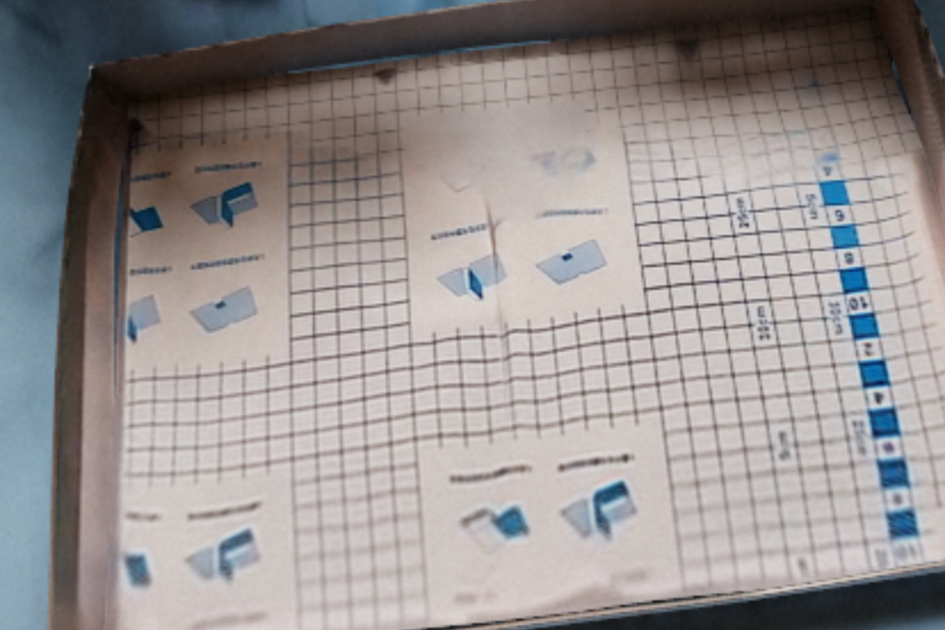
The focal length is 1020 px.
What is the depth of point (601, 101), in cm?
45.3
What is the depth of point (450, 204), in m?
0.436
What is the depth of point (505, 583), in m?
0.383
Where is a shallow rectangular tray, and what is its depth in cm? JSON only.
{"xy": [784, 400], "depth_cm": 39.3}
